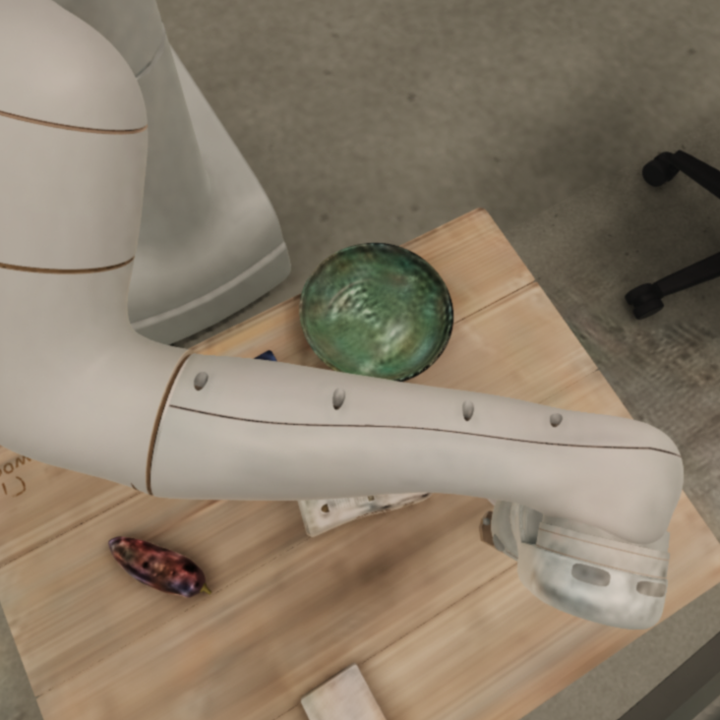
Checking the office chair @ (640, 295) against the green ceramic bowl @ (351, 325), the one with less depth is the green ceramic bowl.
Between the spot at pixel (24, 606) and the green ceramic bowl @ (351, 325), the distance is 53 centimeters.
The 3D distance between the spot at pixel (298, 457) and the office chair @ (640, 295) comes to 120 centimeters.
